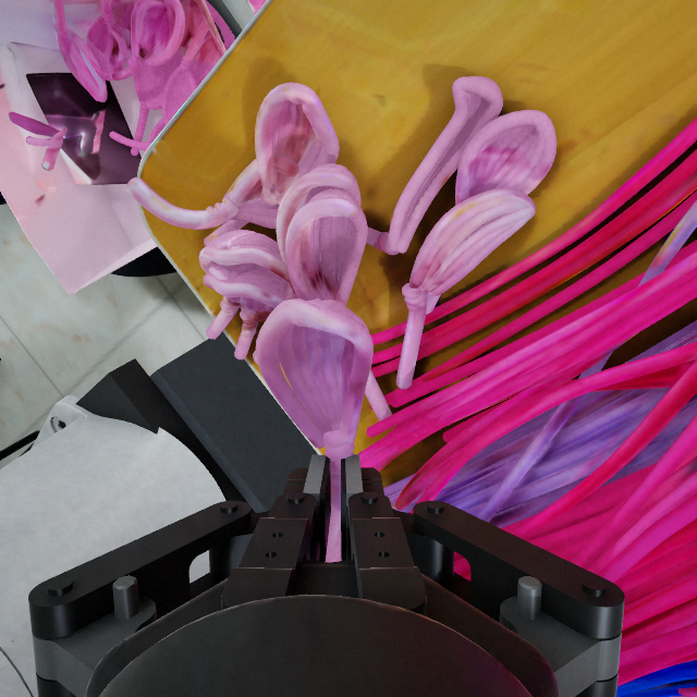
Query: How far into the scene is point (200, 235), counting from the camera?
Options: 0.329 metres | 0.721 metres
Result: 0.329 metres
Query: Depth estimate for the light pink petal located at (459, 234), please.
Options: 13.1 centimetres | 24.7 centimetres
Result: 24.7 centimetres
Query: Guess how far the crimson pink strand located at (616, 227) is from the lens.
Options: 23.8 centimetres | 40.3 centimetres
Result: 23.8 centimetres
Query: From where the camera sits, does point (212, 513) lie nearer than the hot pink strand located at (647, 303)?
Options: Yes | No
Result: Yes
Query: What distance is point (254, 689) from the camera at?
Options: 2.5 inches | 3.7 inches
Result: 2.5 inches
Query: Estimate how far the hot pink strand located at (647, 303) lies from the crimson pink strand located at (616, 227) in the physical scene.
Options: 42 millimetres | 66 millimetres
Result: 42 millimetres
